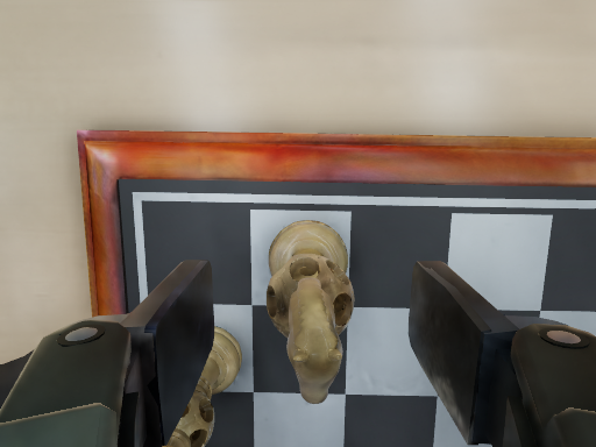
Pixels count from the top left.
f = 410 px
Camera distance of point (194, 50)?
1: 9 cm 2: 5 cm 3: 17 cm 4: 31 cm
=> 3: 17 cm
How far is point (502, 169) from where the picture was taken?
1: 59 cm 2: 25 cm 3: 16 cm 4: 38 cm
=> 3: 16 cm
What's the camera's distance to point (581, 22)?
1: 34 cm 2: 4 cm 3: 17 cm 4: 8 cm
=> 3: 17 cm
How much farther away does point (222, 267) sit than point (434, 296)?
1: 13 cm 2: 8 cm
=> 2: 8 cm
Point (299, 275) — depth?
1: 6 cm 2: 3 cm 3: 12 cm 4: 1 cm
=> 3: 12 cm
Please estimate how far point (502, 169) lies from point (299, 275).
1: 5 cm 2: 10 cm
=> 2: 10 cm
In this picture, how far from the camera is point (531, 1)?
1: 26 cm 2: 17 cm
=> 2: 17 cm
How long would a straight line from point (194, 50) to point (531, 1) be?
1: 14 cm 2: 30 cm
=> 1: 14 cm
